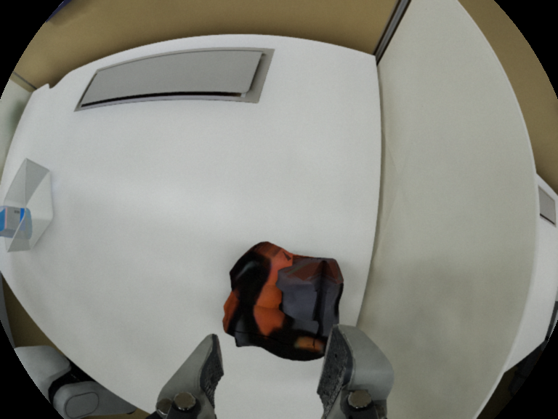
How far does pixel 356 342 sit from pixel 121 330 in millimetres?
378

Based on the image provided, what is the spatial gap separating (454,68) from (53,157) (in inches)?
29.53

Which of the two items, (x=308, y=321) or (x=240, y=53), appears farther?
(x=240, y=53)

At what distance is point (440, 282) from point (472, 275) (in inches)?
1.42

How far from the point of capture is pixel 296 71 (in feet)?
0.965

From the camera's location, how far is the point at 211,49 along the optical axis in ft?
0.993

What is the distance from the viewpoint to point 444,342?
97 mm

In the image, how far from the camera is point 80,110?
0.294 m

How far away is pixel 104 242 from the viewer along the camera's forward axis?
256mm

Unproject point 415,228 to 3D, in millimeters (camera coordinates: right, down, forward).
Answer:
(143, 19, 183)

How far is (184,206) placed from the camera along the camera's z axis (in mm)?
264

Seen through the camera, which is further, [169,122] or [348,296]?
[169,122]

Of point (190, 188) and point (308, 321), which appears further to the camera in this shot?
point (190, 188)

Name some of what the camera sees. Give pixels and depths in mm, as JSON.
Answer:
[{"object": "translucent plastic tray", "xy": [46, 193], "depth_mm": 247}]

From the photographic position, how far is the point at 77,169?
27.4 centimetres

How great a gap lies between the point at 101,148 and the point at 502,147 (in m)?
0.533

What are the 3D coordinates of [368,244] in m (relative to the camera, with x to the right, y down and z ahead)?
(0.120, 0.046, 0.258)

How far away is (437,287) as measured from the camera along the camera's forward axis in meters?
0.128
